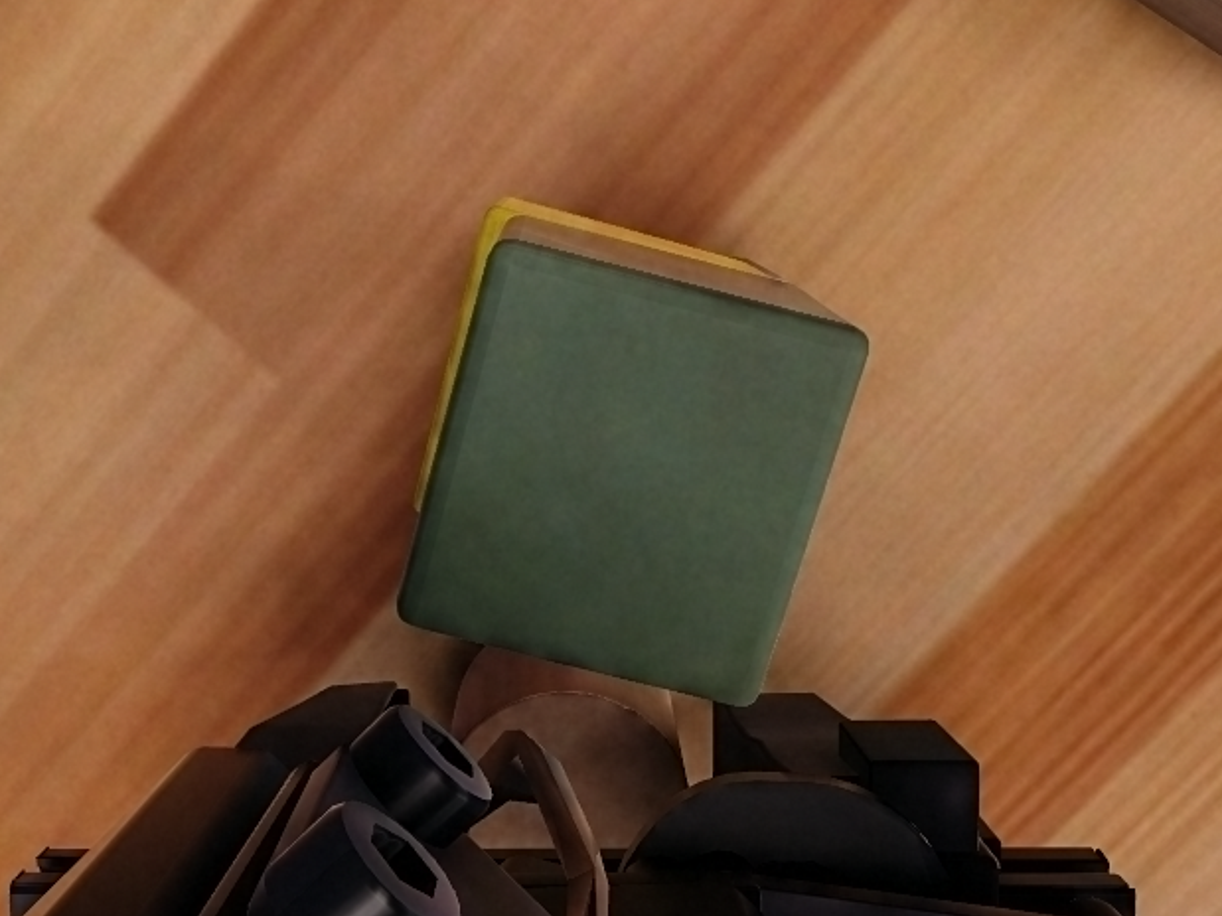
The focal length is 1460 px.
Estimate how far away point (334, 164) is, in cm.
17.8
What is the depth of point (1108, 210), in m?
0.180
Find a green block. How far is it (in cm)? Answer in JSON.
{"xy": [687, 409], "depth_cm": 9.8}
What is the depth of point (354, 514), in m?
0.187
